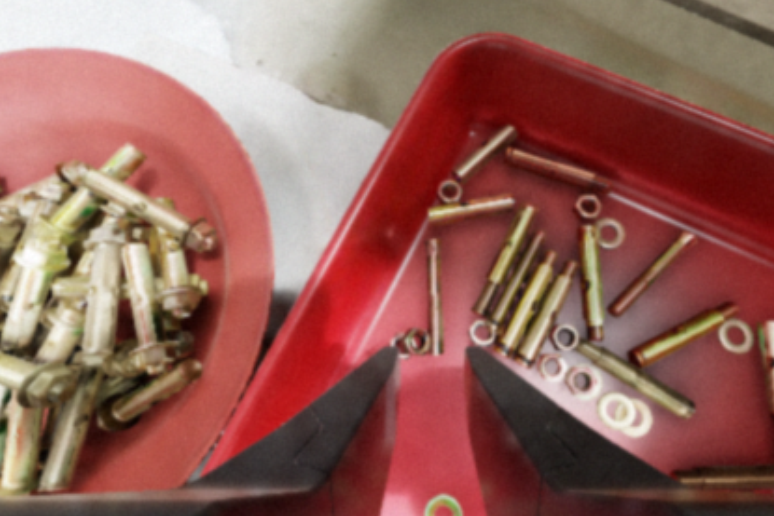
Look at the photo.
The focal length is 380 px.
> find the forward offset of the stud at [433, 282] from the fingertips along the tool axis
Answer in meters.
0.082m.
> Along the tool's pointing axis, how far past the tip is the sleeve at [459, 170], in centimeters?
10.7cm.
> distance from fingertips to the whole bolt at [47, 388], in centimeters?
13.5cm.
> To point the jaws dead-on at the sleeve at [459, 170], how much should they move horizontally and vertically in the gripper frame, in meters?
0.014m right; 0.045m up.
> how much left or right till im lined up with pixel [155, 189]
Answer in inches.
5.6in left.
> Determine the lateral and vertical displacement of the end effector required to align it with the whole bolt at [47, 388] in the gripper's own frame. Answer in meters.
0.131m left; 0.024m down.
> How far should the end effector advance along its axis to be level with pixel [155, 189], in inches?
4.4in.
